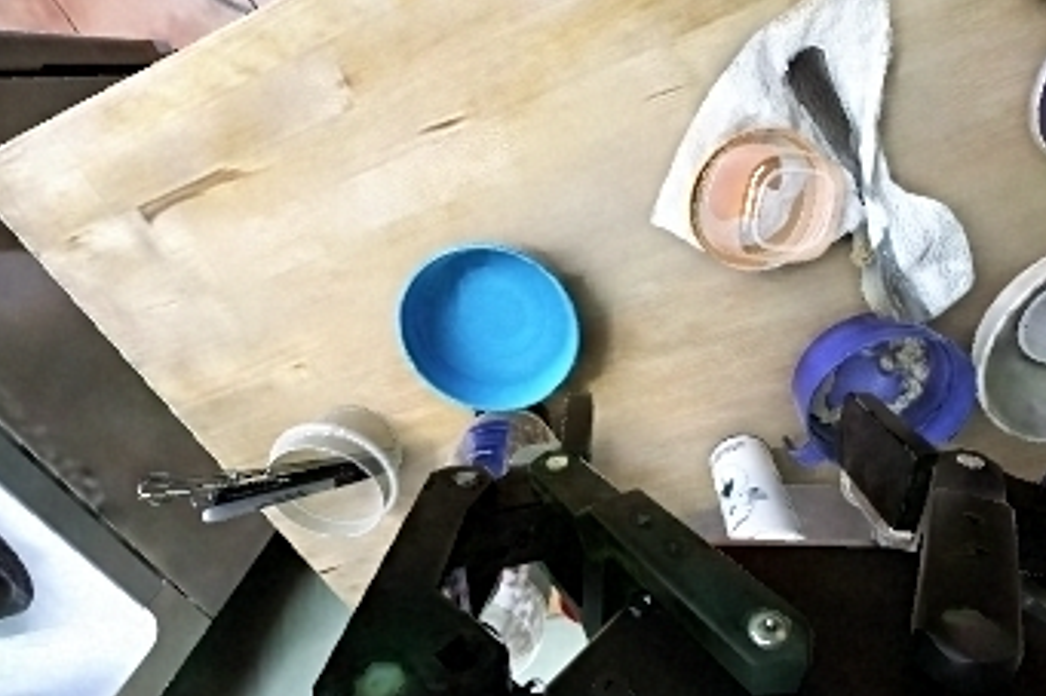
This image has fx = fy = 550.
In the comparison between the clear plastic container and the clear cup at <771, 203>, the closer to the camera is the clear cup.
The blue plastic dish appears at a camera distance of 38.7 cm.
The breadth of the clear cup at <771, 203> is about 7.8 cm.
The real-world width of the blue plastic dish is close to 11.7 cm.
